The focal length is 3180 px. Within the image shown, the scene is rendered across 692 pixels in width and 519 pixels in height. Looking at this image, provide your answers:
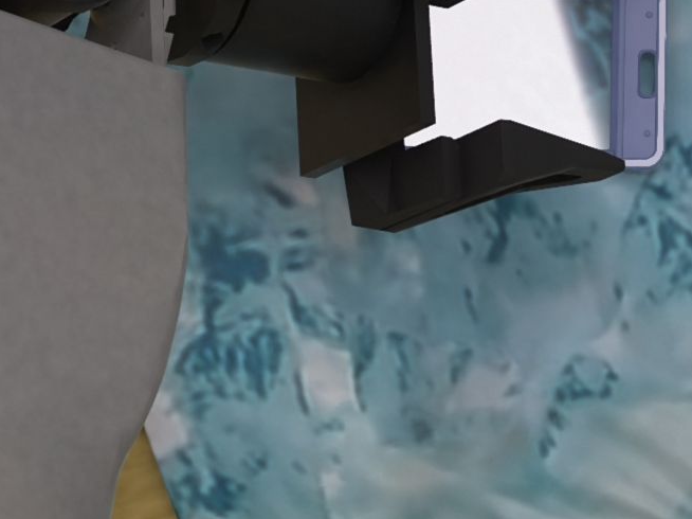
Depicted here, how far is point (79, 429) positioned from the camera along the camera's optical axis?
0.856 meters

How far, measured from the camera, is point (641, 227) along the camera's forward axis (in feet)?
3.632

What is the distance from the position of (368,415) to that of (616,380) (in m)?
0.087

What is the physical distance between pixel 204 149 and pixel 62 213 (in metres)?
0.260

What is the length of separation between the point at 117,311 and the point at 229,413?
0.248 meters

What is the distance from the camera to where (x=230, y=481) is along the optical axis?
3.636 ft

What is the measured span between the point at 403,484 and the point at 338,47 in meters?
0.191

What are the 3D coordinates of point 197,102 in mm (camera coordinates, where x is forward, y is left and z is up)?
(1122, 52, 55)

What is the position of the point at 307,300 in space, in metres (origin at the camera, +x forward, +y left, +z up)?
(1.113, 0.014, -0.014)

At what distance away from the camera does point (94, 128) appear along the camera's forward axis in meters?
0.882

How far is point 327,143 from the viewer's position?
1.003 metres

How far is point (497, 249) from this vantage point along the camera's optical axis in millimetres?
1110

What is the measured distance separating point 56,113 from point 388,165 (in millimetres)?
164

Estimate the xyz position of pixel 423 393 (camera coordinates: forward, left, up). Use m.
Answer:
(1.104, -0.027, -0.047)

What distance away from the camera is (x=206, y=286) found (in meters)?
1.118

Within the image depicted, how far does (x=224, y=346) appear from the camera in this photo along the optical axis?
1.115m

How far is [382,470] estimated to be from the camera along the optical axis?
1100 millimetres

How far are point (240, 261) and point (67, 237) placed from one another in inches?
10.15
